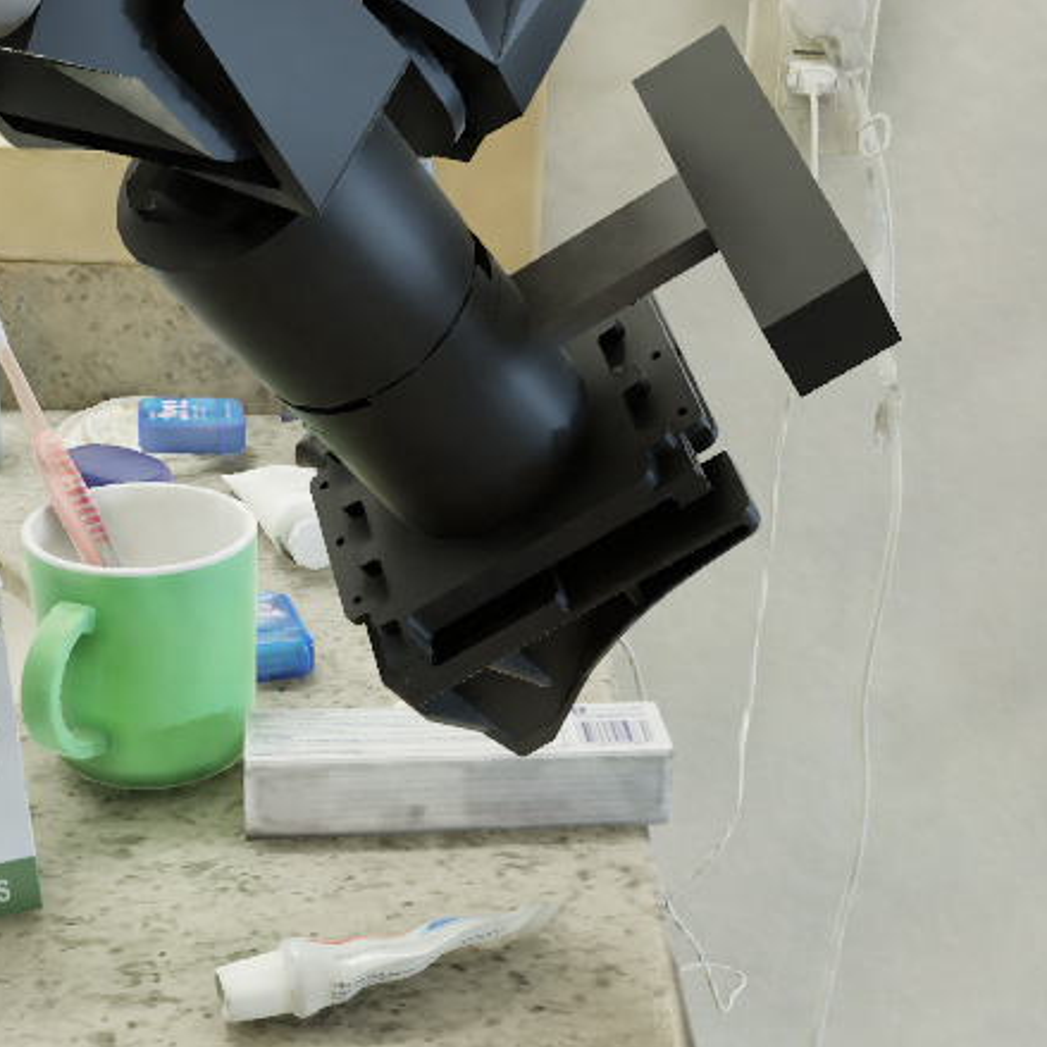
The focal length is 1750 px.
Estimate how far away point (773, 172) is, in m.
0.382
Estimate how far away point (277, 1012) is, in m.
0.491
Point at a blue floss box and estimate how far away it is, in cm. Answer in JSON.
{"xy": [156, 413], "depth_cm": 85.7}
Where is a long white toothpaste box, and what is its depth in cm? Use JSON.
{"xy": [306, 757], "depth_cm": 57.0}
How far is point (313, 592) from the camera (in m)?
0.751
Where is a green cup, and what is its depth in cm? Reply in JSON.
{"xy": [137, 640], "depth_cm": 56.7}
